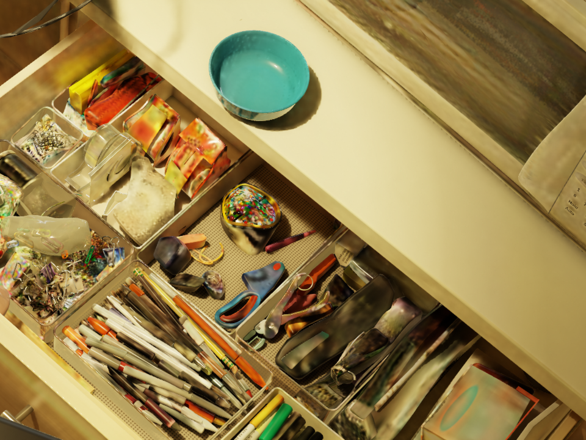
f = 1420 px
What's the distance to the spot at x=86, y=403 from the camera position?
4.8 feet

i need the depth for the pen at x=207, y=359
5.4 feet

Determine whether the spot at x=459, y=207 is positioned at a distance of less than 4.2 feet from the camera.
No

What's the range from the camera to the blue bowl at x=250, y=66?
5.5 feet

